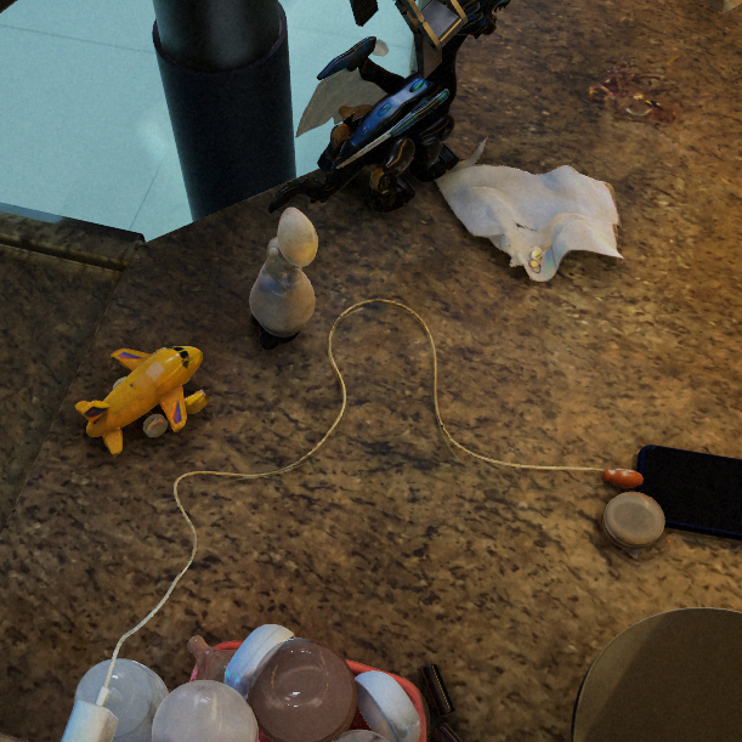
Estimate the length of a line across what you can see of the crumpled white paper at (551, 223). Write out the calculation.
Real span: about 20.3 cm
Edges: (444, 174), (621, 255)
Span in the image = sqrt((621 - 444)^2 + (255 - 174)^2) = 195 px
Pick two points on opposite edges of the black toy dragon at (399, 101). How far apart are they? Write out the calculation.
Real span: about 14.9 cm
Edges: (320, 72), (455, 122)
Span in the image = sqrt((455 - 320)^2 + (122 - 72)^2) = 144 px
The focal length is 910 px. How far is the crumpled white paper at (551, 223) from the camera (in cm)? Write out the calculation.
Distance from the camera = focal length * real span / span in the image = 910 * 20.3 / 195 = 94.7 cm
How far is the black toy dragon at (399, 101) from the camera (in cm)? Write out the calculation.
Distance from the camera = focal length * real span / span in the image = 910 * 14.9 / 144 = 94.2 cm
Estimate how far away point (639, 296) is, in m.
0.90
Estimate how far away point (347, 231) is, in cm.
95.6
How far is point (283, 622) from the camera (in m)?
0.79
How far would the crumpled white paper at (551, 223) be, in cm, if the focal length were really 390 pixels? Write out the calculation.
Distance from the camera = focal length * real span / span in the image = 390 * 20.3 / 195 = 40.6 cm
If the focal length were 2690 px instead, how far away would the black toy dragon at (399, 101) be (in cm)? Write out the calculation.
Distance from the camera = focal length * real span / span in the image = 2690 * 14.9 / 144 = 278.3 cm
